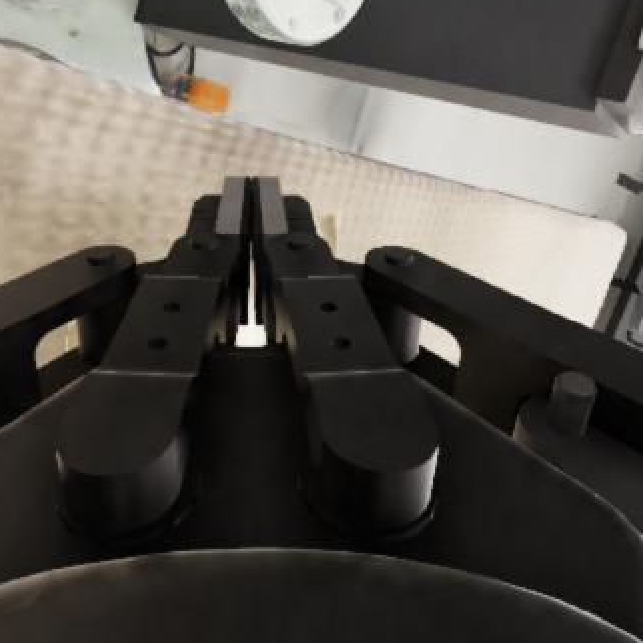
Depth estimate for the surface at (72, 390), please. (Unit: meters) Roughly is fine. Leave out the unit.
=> 0.08
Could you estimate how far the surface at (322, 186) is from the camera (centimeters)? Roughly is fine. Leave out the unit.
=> 29
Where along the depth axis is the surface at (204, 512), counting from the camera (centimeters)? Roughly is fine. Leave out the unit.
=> 7
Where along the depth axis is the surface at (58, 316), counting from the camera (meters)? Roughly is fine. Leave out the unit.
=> 0.10
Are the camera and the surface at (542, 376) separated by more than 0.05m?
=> yep
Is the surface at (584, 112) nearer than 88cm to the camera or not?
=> yep
